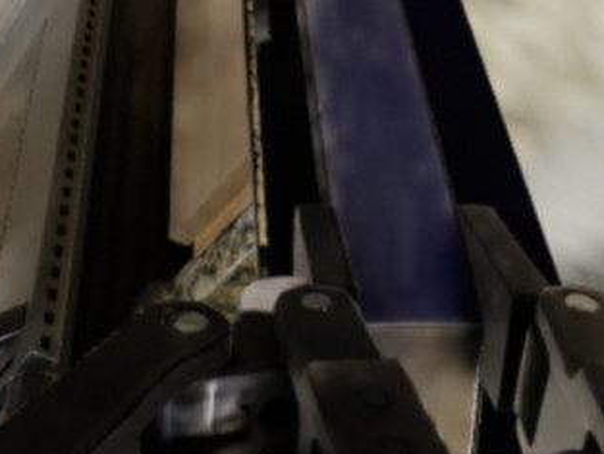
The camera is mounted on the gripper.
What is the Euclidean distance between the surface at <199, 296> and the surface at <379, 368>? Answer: ~44.4 cm.
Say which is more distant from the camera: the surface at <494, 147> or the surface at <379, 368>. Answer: The surface at <494, 147>.
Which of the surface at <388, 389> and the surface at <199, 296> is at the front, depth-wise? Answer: The surface at <388, 389>.
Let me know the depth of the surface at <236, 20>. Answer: ~71.1 cm.
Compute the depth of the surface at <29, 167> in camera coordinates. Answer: ~71.5 cm.
